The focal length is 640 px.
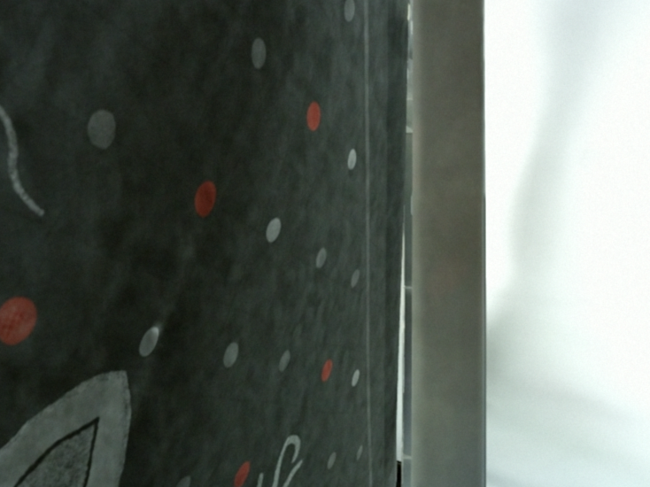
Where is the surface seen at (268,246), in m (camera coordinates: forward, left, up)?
(0.234, 0.020, -0.001)

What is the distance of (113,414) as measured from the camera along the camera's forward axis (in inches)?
6.95

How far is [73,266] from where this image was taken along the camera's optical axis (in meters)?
0.152

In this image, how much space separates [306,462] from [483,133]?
0.202 meters

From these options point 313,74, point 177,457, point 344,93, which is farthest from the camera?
point 344,93

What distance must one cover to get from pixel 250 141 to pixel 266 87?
0.061 ft

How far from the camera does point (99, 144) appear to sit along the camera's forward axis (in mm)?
150

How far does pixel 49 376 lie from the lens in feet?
0.506

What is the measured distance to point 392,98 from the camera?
31.1 centimetres

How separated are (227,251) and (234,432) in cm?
7.6

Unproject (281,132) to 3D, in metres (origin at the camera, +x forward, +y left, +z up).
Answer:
(0.224, 0.015, 0.039)

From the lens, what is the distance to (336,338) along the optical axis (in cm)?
31.3

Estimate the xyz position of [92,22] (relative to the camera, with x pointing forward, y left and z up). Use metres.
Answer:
(0.140, 0.051, 0.048)

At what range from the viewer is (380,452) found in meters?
0.427

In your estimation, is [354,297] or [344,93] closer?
[344,93]

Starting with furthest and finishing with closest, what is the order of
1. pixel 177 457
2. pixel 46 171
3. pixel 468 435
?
pixel 177 457 > pixel 468 435 > pixel 46 171

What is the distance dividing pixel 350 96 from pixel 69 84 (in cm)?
14.7

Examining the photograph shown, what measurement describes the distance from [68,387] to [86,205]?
4.7 centimetres

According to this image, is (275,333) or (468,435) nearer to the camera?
(468,435)

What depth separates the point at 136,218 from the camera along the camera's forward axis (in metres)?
0.166

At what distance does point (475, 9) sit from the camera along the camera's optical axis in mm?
180

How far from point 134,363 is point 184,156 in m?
0.060

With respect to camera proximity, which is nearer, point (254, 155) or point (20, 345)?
point (20, 345)
